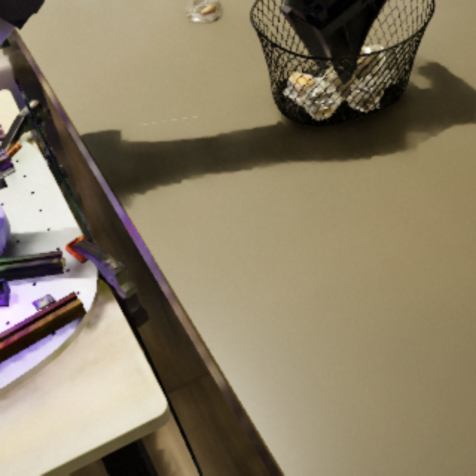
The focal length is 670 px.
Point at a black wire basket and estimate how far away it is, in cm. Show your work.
Location: (290, 115)
Opposite edges: (266, 63), (413, 63)
Span in pixels = 413 − 266 = 147 px
True span ≈ 15.9 cm
Distance from the camera = focal length × true span ÷ span in pixels = 670 × 15.9 ÷ 147 = 72.5 cm
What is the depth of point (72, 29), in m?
0.945
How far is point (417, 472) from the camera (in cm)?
45.8
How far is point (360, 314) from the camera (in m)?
0.556
